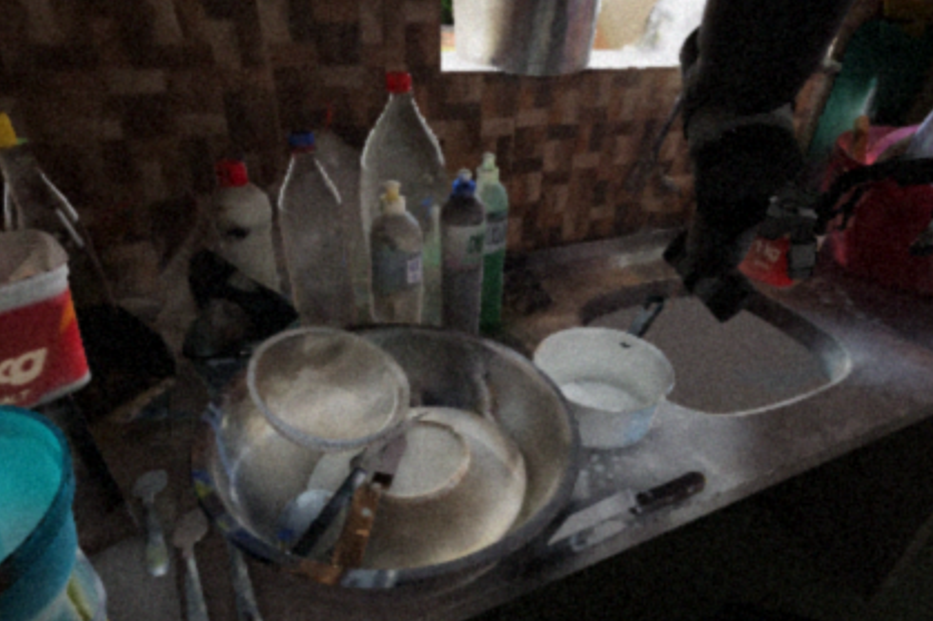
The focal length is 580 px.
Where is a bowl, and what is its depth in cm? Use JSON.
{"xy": [326, 395], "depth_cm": 63.5}
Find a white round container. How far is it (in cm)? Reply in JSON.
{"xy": [600, 359], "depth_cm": 79.1}
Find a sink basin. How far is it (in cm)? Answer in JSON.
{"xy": [764, 306], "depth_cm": 105.0}
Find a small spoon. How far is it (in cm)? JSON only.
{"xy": [141, 486], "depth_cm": 59.4}
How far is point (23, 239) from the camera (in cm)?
49.0
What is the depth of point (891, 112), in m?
1.23
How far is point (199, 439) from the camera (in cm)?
50.8
